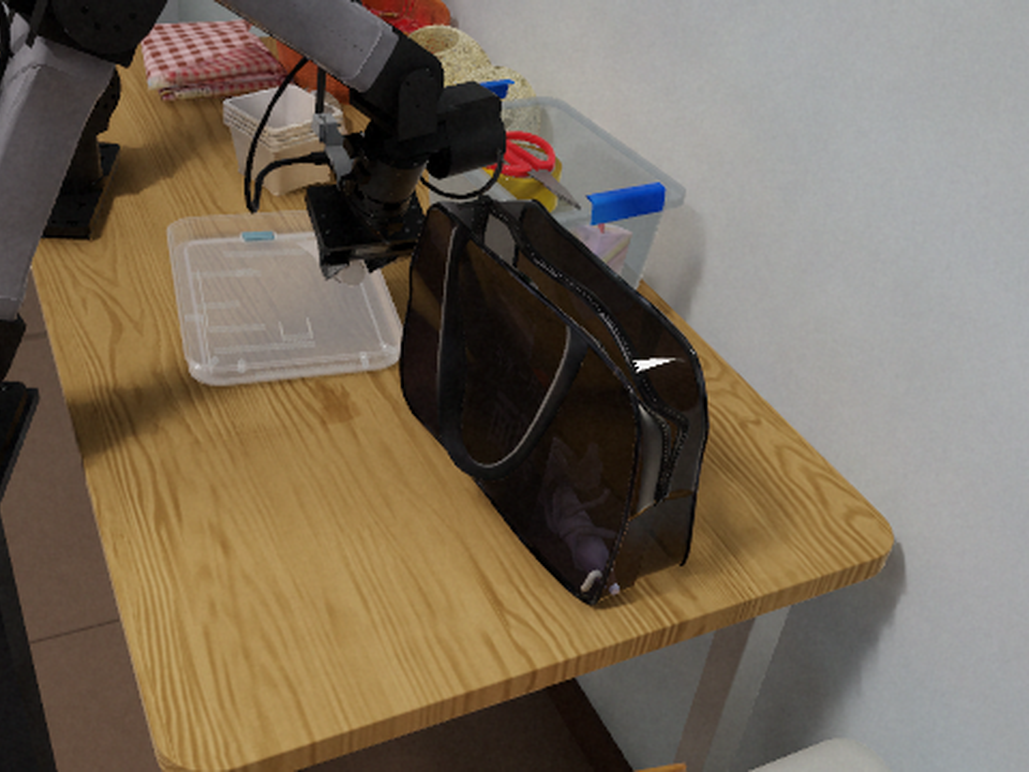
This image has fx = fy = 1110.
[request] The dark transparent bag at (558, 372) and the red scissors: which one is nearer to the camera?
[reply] the dark transparent bag
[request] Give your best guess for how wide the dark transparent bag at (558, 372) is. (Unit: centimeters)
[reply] 19.1 cm
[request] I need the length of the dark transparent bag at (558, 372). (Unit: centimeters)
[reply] 32.3 cm
